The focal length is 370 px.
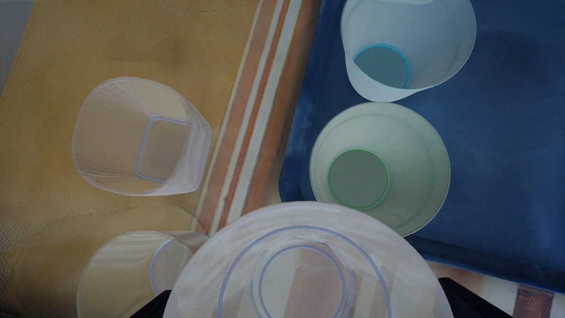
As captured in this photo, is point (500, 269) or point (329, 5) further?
point (329, 5)

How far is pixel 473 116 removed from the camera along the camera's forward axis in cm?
27.3

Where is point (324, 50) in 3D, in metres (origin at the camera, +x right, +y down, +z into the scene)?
(0.031, -0.082, 0.280)

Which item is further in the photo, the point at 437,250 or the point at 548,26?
the point at 548,26

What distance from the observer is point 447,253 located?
25.5 cm

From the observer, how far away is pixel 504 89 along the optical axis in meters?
0.274

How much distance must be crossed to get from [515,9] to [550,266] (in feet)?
0.621

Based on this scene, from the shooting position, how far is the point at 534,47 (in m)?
0.277

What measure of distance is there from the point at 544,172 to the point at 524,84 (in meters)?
0.066

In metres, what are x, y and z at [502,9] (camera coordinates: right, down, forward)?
(0.167, -0.113, 0.282)

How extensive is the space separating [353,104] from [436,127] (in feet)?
0.208

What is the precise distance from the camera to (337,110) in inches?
10.98

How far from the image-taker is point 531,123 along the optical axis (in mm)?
270

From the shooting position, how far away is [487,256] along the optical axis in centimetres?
25.9

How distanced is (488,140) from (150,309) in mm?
259

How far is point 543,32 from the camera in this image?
27.8 cm
